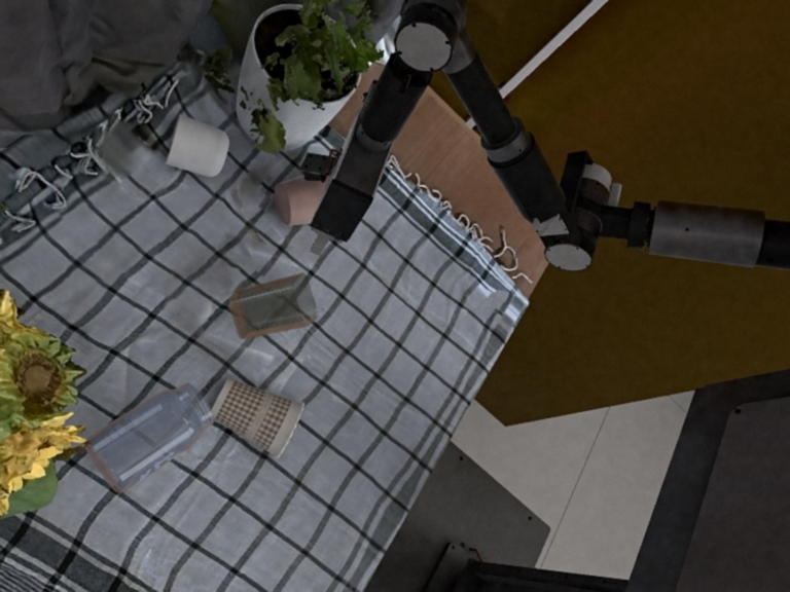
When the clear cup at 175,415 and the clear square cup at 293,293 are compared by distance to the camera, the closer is the clear cup.
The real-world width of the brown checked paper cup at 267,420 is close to 5.8 cm.
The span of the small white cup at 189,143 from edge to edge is 6.9 cm.
